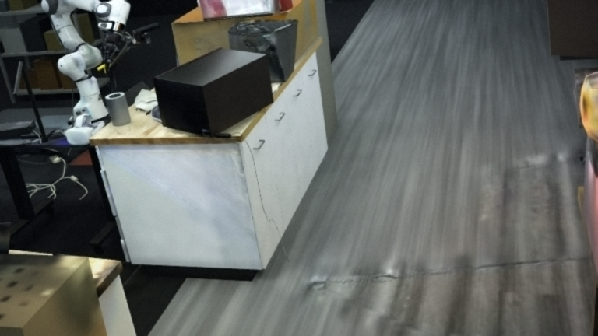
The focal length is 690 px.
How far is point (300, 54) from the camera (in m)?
4.30
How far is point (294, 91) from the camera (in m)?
4.12
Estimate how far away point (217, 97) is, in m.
3.21
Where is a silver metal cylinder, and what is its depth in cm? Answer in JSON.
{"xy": [122, 113], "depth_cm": 356.7}
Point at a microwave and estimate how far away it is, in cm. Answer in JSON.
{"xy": [224, 87], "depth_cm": 324.1}
